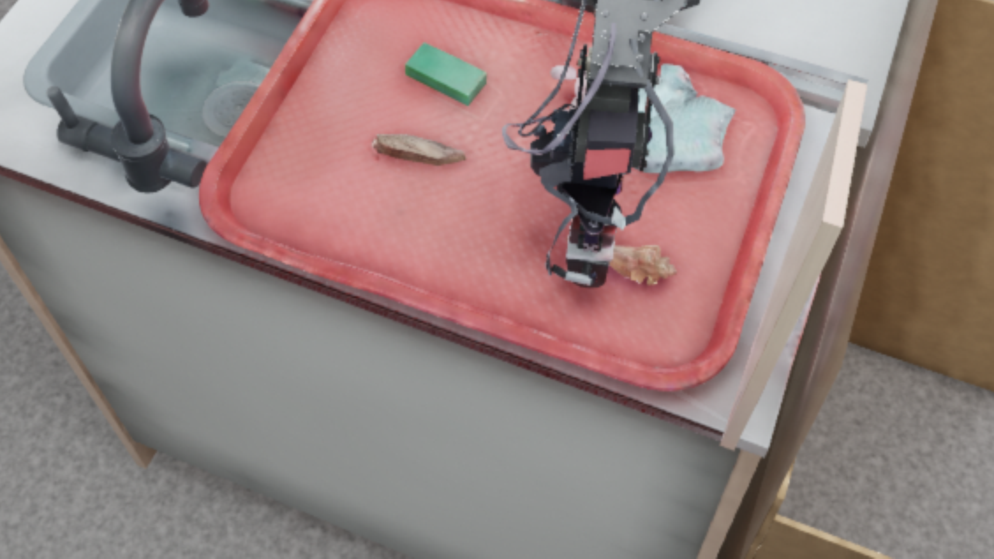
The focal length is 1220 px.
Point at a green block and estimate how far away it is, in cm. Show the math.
Pixel: (443, 78)
Edge pixels: (411, 56), (481, 91)
Span in the image = √((481 − 411)² + (91 − 56)²) = 78 px
True span ≈ 6.4 cm
Distance from the camera = focal length × true span / span in the image = 1220 × 6.4 / 78 = 100.1 cm
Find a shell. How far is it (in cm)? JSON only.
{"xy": [638, 260], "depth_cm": 86.4}
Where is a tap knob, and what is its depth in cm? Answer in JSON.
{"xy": [80, 127], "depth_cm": 94.7}
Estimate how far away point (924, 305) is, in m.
1.53
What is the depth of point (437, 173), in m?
0.94
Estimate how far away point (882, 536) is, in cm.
151.7
